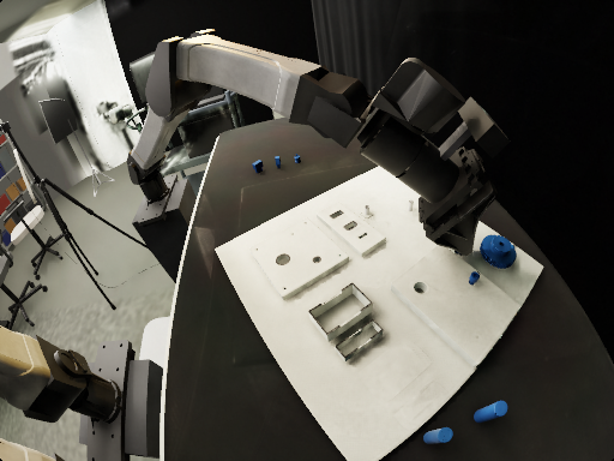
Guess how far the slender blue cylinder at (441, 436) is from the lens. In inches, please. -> About 6.1 inches.
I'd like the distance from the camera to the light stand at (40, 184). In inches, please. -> About 34.5 inches.
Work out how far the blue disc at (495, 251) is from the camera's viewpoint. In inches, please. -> About 12.4 inches.
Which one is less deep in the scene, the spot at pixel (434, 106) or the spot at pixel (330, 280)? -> The spot at pixel (434, 106).
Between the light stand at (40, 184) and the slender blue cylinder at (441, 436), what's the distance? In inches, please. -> About 69.2 inches.
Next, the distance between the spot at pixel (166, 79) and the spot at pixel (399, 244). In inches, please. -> About 16.0 inches.
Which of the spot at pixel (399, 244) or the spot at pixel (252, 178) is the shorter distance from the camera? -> The spot at pixel (399, 244).
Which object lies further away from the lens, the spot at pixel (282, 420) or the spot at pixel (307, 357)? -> The spot at pixel (307, 357).
